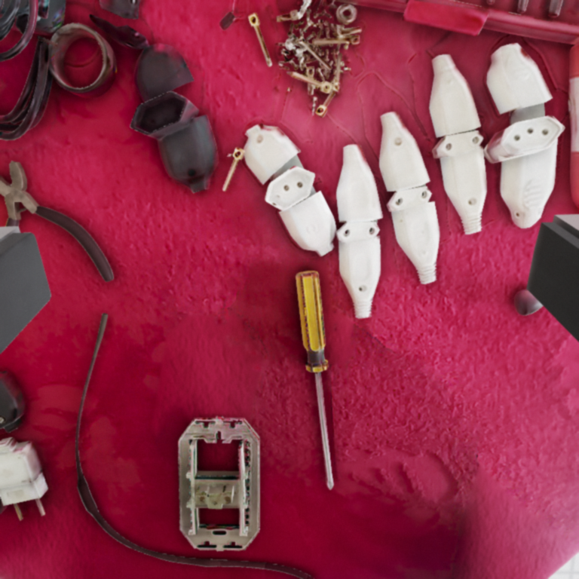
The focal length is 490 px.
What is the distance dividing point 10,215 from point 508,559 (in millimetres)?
486

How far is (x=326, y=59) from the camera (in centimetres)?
34.1

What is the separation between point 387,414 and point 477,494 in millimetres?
104

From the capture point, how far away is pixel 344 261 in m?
0.363

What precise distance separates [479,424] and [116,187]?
1.110ft

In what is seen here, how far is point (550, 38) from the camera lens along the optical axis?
33.5cm

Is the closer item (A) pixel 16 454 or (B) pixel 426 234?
(B) pixel 426 234

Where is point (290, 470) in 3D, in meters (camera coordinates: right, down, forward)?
(0.001, 0.149, 0.400)

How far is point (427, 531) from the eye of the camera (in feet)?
1.339

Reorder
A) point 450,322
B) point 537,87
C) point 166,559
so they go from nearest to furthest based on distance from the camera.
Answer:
point 537,87 → point 450,322 → point 166,559

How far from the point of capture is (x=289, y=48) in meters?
0.336

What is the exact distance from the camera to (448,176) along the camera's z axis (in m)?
0.353

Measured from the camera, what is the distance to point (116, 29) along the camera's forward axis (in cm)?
32.7

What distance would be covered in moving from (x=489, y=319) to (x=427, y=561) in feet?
0.703

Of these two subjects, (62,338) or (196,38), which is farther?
(62,338)

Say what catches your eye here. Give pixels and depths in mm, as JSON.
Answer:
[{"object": "yellow handled screwdriver", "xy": [307, 300], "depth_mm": 357}, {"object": "white plug adapter", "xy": [25, 476], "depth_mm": 383}, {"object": "white plug housing", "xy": [405, 202], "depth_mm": 348}, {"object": "black open plug housing", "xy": [180, 120], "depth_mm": 319}, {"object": "white socket housing", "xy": [292, 177], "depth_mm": 338}]

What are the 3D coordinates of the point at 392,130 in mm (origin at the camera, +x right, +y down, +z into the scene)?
(73, -113, 345)

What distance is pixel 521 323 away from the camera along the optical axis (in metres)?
0.377
